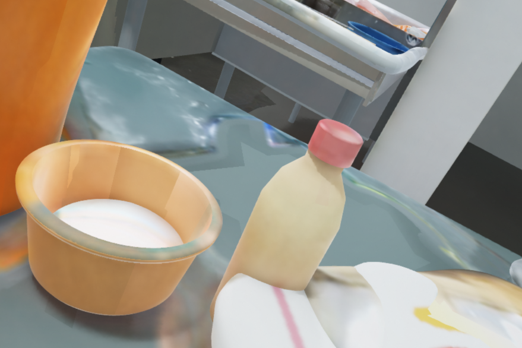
Looking at the small orange tub @ (133, 220), how wide is it, in centimetres?
Probably around 11.7 cm.
